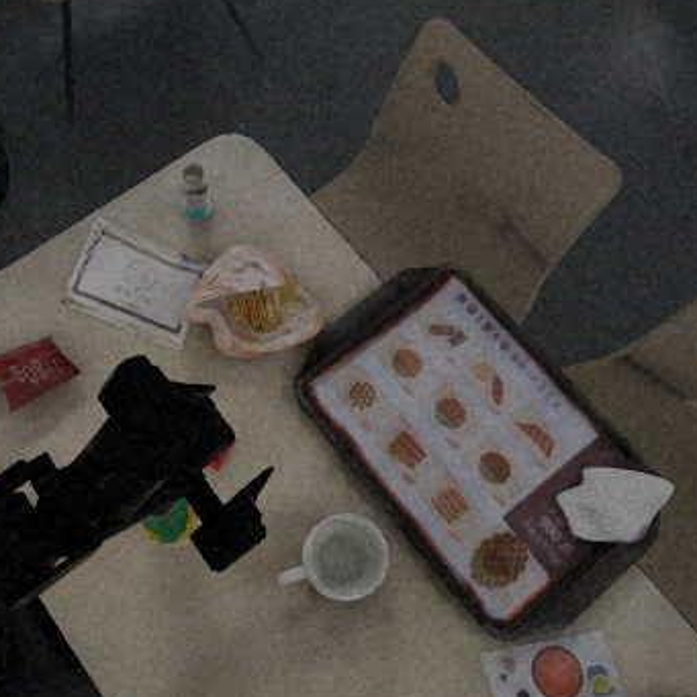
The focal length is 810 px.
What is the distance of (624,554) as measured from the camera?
101.8 centimetres

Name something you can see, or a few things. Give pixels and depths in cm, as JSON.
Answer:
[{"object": "white tissue", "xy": [599, 501], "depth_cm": 101.9}, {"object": "red cardboard box", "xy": [35, 360], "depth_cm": 97.0}, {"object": "dark grey tray", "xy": [577, 591], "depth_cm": 99.8}, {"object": "printed tray liner", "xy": [462, 370], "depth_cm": 107.7}]

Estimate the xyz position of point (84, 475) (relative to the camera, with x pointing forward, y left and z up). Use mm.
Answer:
(519, 173, -83)

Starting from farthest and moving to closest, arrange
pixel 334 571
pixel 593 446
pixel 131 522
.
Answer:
pixel 593 446, pixel 334 571, pixel 131 522

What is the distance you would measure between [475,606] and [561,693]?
128 millimetres

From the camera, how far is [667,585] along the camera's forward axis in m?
1.363

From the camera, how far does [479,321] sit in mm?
1100

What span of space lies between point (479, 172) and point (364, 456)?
19.07 inches

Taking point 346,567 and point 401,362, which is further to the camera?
point 401,362

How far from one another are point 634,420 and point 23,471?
3.497ft

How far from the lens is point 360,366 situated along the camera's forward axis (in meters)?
1.062

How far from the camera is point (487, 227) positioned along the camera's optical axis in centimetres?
131.8

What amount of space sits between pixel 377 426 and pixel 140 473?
0.546 m

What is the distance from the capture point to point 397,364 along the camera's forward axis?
1069mm

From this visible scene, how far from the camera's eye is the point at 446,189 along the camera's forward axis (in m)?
1.332

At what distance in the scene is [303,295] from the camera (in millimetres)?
1065

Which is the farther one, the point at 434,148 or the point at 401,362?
the point at 434,148

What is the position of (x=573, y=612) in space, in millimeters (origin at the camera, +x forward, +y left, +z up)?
(991, -252, -299)
